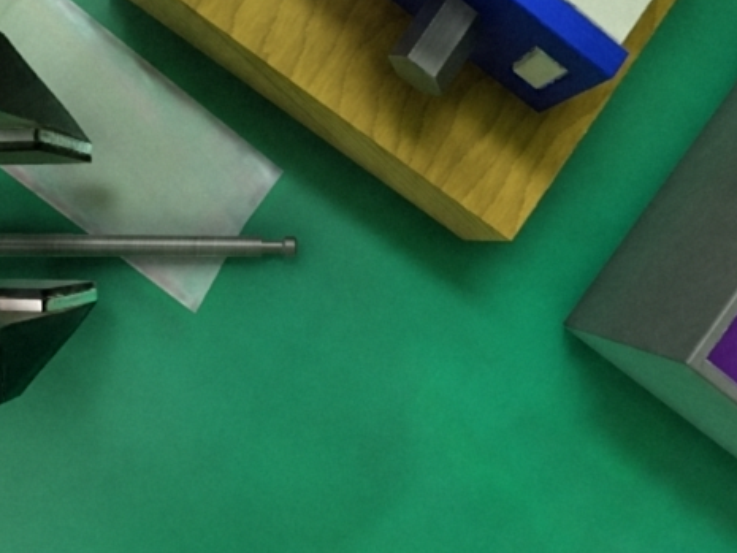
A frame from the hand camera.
Q: Where along the depth axis is the surface at (485, 387), counting from the camera?
(A) 20 centimetres
(B) 11 centimetres
A: A
Q: checking depth order, the surface at (560, 165) or the surface at (349, 406) nearer the camera?
(A) the surface at (560, 165)
(B) the surface at (349, 406)
A: A
Q: Along the viewing direction, how far away is the surface at (593, 113)?
(A) 15 centimetres
(B) 11 centimetres
A: A
Q: How far from the camera would you say the surface at (61, 251) is?
(A) 7 centimetres
(B) 4 centimetres
(C) 17 centimetres
(D) 11 centimetres
A: C
